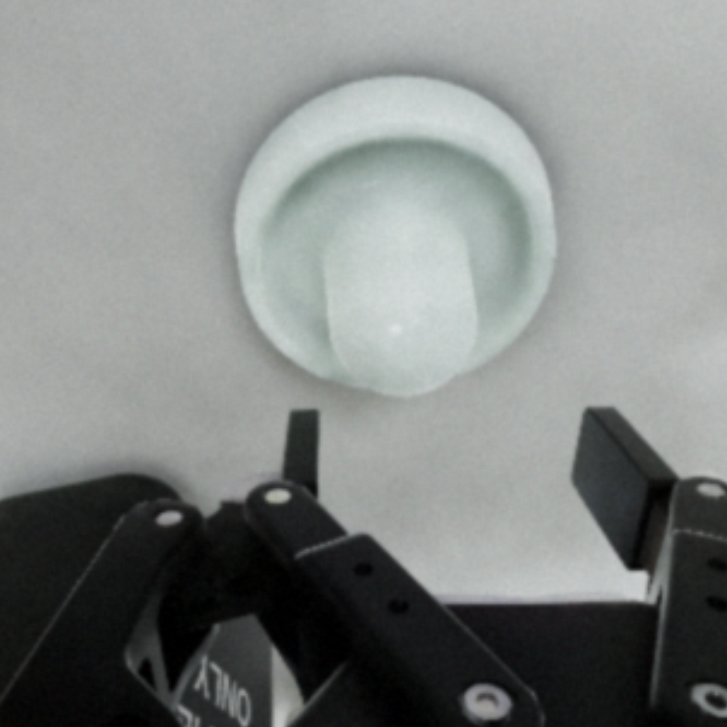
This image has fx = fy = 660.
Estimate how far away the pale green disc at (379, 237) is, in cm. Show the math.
True size: about 9.6 cm
Opposite edges: (235, 237), (556, 237)
Size in pixels = 556 - 235 = 321 px
Depth = focal length * true size / size in pixels = 660 * 9.6 / 321 = 19.7 cm
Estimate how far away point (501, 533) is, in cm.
36.4
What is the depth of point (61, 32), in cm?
17.6
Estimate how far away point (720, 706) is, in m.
0.07
